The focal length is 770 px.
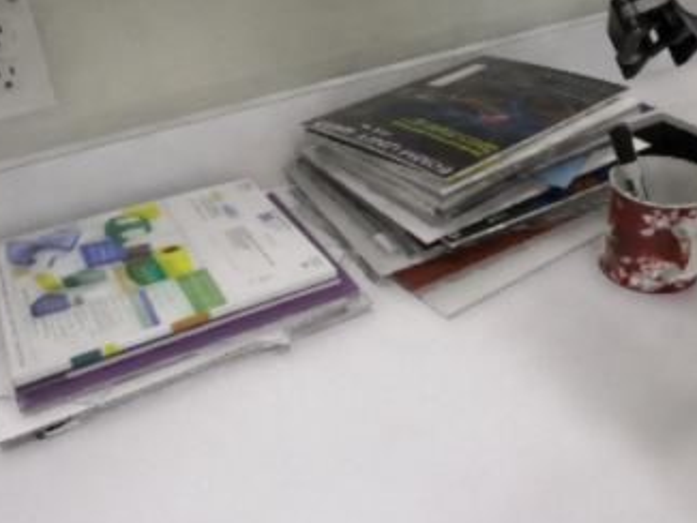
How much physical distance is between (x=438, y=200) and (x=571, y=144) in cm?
18.8

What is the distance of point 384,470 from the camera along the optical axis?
0.533 meters

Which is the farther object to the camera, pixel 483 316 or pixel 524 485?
pixel 483 316

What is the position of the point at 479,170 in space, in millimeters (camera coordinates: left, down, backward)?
(-117, -81, -675)

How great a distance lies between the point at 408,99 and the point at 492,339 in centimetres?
30.6

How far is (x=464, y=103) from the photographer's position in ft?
2.594

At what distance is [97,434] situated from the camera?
0.581 m

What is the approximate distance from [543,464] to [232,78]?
523mm

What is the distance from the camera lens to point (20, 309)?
2.102ft

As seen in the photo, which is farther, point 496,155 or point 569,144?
point 569,144

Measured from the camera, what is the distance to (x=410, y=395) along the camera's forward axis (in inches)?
23.30

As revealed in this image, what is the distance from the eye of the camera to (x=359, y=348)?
64.2cm

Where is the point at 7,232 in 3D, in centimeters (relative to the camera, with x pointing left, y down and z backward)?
(33.2, -2.9, -76.0)

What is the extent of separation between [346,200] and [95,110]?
0.267 metres

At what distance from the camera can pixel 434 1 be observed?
910mm

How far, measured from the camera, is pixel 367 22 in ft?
2.886
